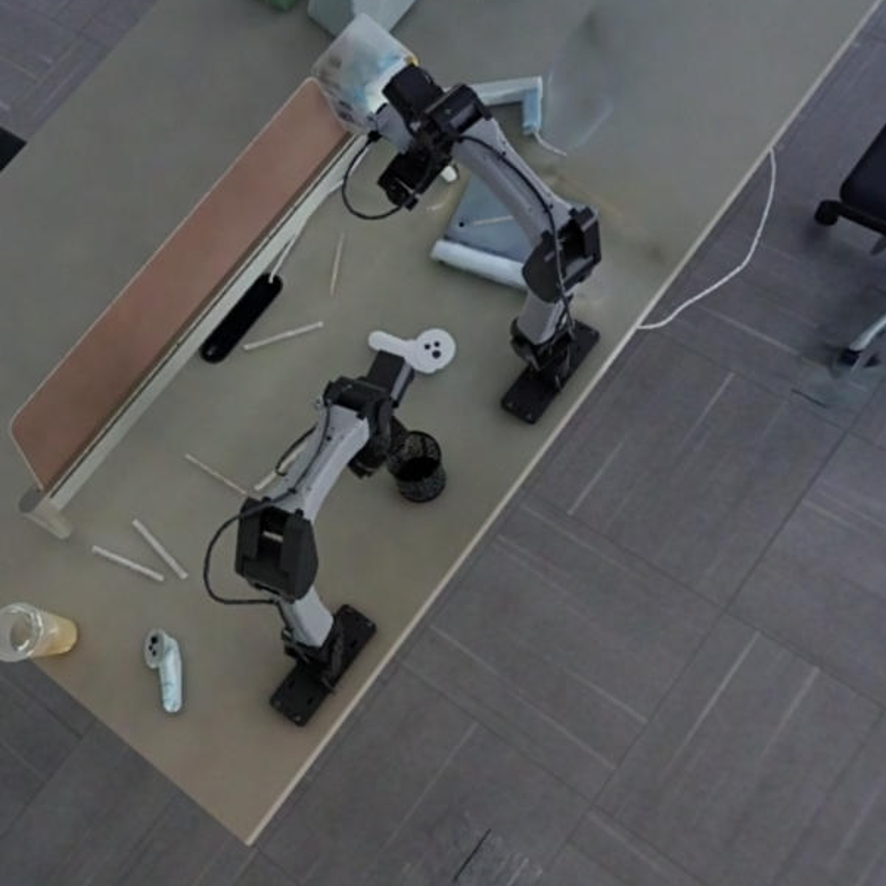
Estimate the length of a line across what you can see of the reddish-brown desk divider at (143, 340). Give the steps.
Physical size ≈ 85.8 cm
Edges: (19, 504), (328, 98)
Size in the image = √((328 - 19)² + (504 - 98)²) = 510 px
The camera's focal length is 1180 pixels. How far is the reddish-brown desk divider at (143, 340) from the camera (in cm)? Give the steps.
Distance = focal length · physical size / size in the image = 1180 · 85.8 / 510 = 198.5 cm
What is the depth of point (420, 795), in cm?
249.3
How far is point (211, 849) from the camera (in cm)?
254.3
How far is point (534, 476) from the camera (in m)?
2.72
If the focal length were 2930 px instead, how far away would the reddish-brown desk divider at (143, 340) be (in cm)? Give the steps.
Distance = focal length · physical size / size in the image = 2930 · 85.8 / 510 = 492.9 cm
